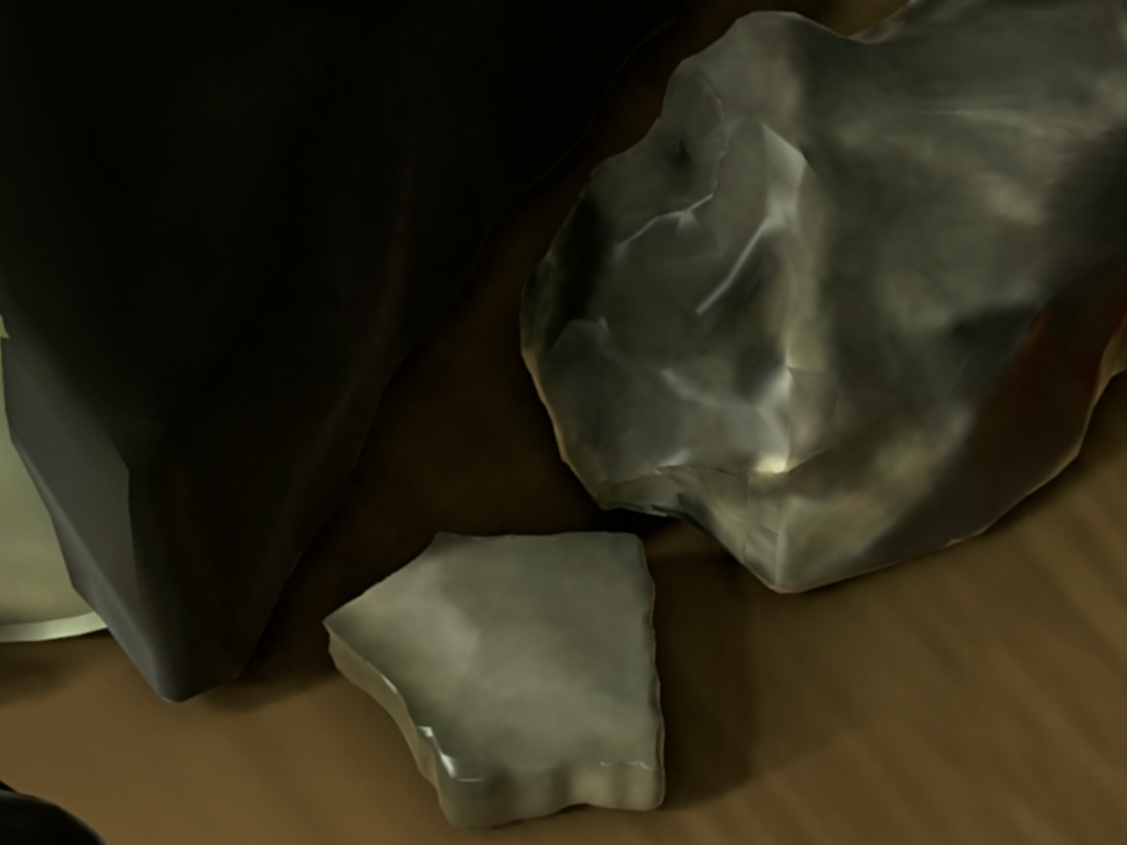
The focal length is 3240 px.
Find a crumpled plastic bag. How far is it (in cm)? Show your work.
Pixel: (711, 275)
Edges: (859, 32), (859, 573)
Size in the image = 573 - 32 = 541 px
True size: about 6.7 cm
Distance = focal length * true size / size in the image = 3240 * 6.7 / 541 = 40.1 cm
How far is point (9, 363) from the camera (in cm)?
35.3
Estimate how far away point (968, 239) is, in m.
0.39
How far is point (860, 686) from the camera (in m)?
0.40
